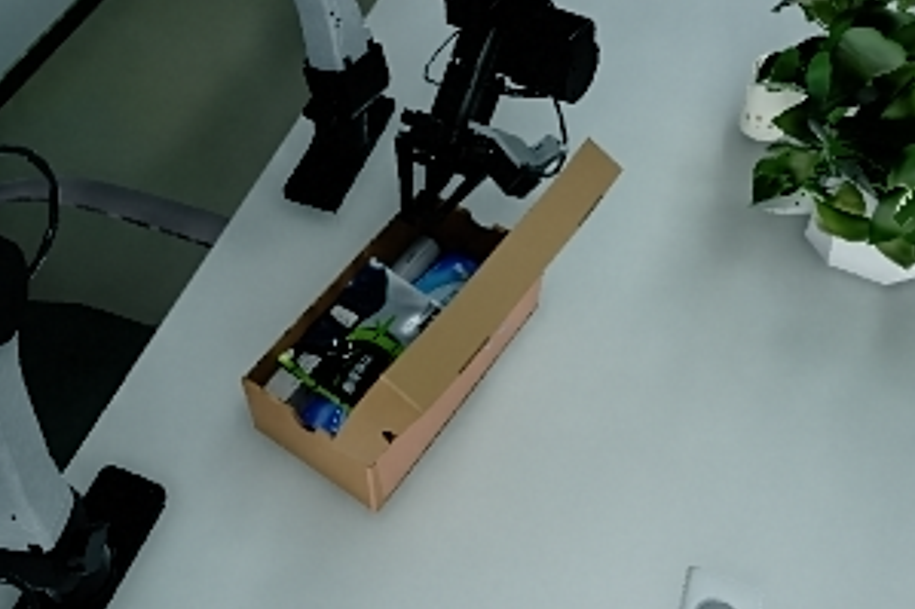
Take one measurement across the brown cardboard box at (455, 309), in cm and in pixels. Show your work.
Actual span ≈ 17.4 cm
Edges: (368, 241), (504, 347)
Span in pixels = √((504 - 368)² + (347 - 241)²) = 172 px
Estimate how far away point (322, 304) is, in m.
0.92
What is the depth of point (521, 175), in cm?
81.2
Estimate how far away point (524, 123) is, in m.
1.17
